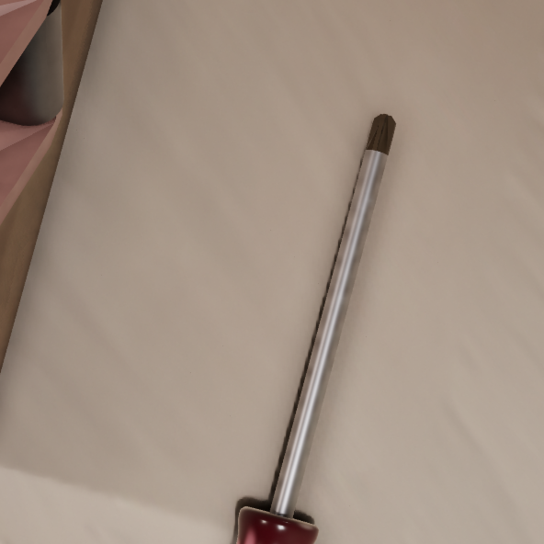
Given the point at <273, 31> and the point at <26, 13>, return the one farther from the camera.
the point at <273, 31>

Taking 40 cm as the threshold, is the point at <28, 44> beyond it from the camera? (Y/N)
N

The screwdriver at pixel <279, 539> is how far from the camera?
approximately 39.2 cm

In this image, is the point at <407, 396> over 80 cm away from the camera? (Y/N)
N

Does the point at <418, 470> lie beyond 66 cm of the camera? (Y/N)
N

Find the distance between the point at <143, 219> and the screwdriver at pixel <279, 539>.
approximately 8.8 cm

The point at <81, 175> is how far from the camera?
approximately 42.0 cm

